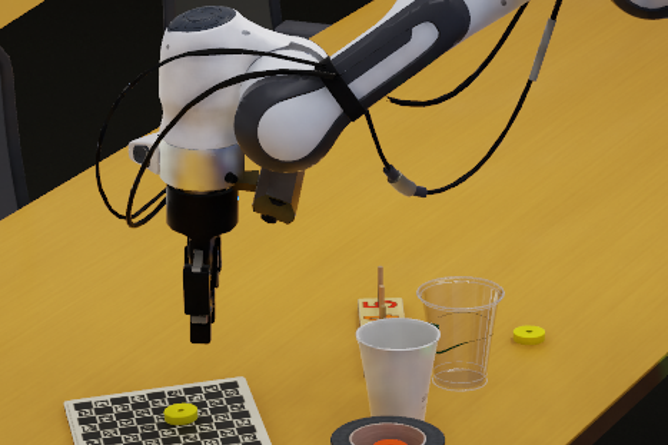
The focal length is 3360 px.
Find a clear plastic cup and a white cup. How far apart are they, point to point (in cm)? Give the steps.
Clear plastic cup: at (474, 315), depth ≈ 362.4 cm
White cup: at (391, 361), depth ≈ 351.4 cm
Offset in the image plane ≈ 10.6 cm
Depth offset = 362.4 - 351.4 = 11.0 cm
Distance = √(offset in the image plane² + depth offset²) = √(10.6² + 11.0²) = 15.3 cm
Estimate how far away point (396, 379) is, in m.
3.525
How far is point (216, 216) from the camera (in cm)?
345.8
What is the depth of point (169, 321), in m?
3.877
